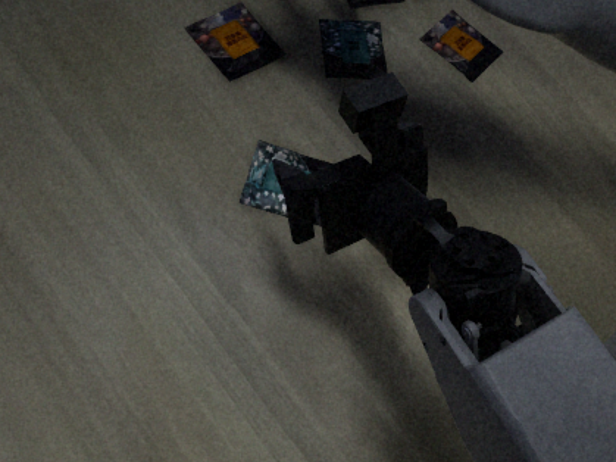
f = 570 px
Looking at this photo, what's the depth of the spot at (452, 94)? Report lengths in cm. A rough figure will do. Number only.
73
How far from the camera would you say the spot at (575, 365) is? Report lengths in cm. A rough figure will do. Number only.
34
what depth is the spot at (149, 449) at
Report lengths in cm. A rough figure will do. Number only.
51
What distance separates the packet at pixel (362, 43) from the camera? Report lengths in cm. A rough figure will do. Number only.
73
